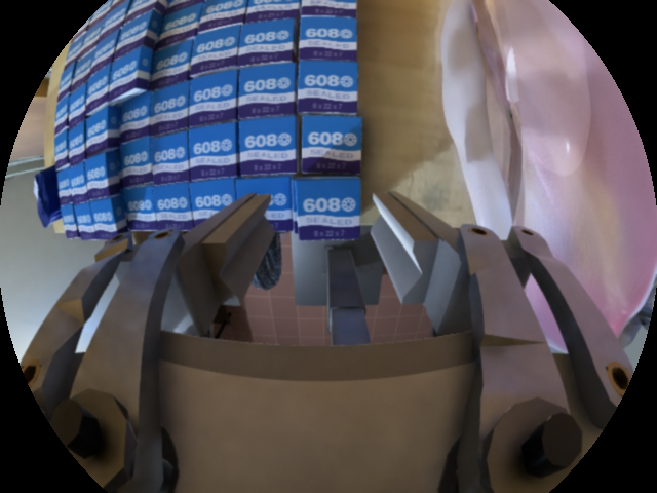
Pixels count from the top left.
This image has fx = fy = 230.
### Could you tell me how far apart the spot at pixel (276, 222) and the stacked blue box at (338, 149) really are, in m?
about 0.059 meters

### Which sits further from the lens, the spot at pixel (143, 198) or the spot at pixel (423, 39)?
the spot at pixel (143, 198)

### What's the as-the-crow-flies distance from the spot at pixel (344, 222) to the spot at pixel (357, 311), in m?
about 0.723 meters

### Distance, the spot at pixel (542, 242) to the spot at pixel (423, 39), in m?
about 0.162 meters

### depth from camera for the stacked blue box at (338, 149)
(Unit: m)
about 0.126 meters

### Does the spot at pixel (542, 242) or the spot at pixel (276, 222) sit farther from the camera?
the spot at pixel (276, 222)

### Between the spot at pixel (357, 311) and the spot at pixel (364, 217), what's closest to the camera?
the spot at pixel (364, 217)

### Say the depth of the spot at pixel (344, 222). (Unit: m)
about 0.128 meters

